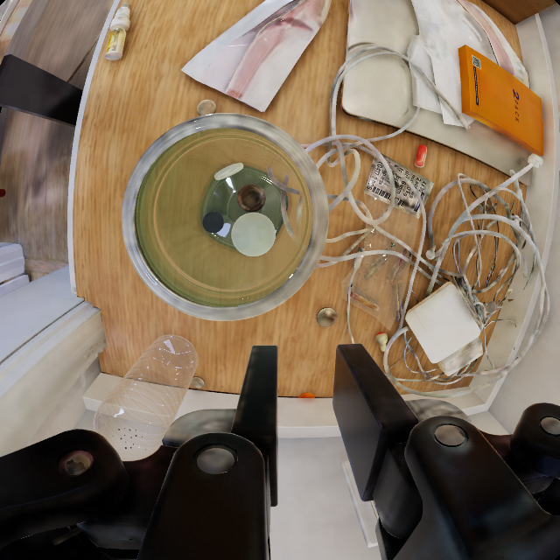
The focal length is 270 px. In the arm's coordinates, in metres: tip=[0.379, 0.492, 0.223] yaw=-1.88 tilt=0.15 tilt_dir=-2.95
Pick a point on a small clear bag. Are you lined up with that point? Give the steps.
Small clear bag: at (368, 272)
Spot straight below the gripper: (272, 248)
Error right in the picture: about 0.101 m
Error up in the picture: about -0.024 m
Picture right, in the arm's axes = (cos(yaw), sin(yaw)) = (cos(-1.88), sin(-1.88)) = (-0.304, -0.953)
Picture up, in the arm's axes = (-sin(yaw), cos(yaw)) = (0.953, -0.304)
Move = error right * picture right + error up * picture up = 0.101 * (-0.304, -0.953) + (-0.024) * (0.953, -0.304) = (-0.054, -0.089) m
Target = tip + move = (0.379, 0.492) + (-0.054, -0.089) = (0.325, 0.403) m
Distance to move = sqrt((-0.054)^2 + (-0.089)^2) = 0.104 m
Lined up (within 0.02 m)? 0.104 >= 0.02, so no
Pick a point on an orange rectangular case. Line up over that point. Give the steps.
Orange rectangular case: at (500, 103)
Spot straight below the gripper: (272, 248)
Error right in the picture: about 0.275 m
Error up in the picture: about 0.199 m
Picture right, in the arm's axes = (cos(yaw), sin(yaw)) = (cos(-1.88), sin(-1.88)) = (-0.304, -0.953)
Picture up, in the arm's axes = (-sin(yaw), cos(yaw)) = (0.953, -0.304)
Move = error right * picture right + error up * picture up = 0.275 * (-0.304, -0.953) + 0.199 * (0.953, -0.304) = (0.106, -0.323) m
Target = tip + move = (0.379, 0.492) + (0.106, -0.323) = (0.485, 0.169) m
Distance to move = sqrt(0.106^2 + (-0.323)^2) = 0.340 m
Already lined up (within 0.02 m)? 0.340 >= 0.02, so no
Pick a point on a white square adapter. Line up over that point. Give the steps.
White square adapter: at (447, 311)
Spot straight below the gripper: (272, 248)
Error right in the picture: about 0.192 m
Error up in the picture: about -0.061 m
Picture right, in the arm's axes = (cos(yaw), sin(yaw)) = (cos(-1.88), sin(-1.88)) = (-0.304, -0.953)
Picture up, in the arm's axes = (-sin(yaw), cos(yaw)) = (0.953, -0.304)
Move = error right * picture right + error up * picture up = 0.192 * (-0.304, -0.953) + (-0.061) * (0.953, -0.304) = (-0.117, -0.164) m
Target = tip + move = (0.379, 0.492) + (-0.117, -0.164) = (0.262, 0.328) m
Distance to move = sqrt((-0.117)^2 + (-0.164)^2) = 0.201 m
Already lined up (within 0.02 m)? 0.201 >= 0.02, so no
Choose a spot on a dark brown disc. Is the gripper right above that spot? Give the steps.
Dark brown disc: at (255, 199)
Spot straight below the gripper: (272, 248)
Error right in the picture: about -0.017 m
Error up in the picture: about 0.049 m
Picture right, in the arm's axes = (cos(yaw), sin(yaw)) = (cos(-1.88), sin(-1.88)) = (-0.304, -0.953)
Picture up, in the arm's axes = (-sin(yaw), cos(yaw)) = (0.953, -0.304)
Move = error right * picture right + error up * picture up = -0.017 * (-0.304, -0.953) + 0.049 * (0.953, -0.304) = (0.052, 0.001) m
Target = tip + move = (0.379, 0.492) + (0.052, 0.001) = (0.431, 0.493) m
Distance to move = sqrt(0.052^2 + 0.001^2) = 0.052 m
Lined up (within 0.02 m)? 0.052 >= 0.02, so no
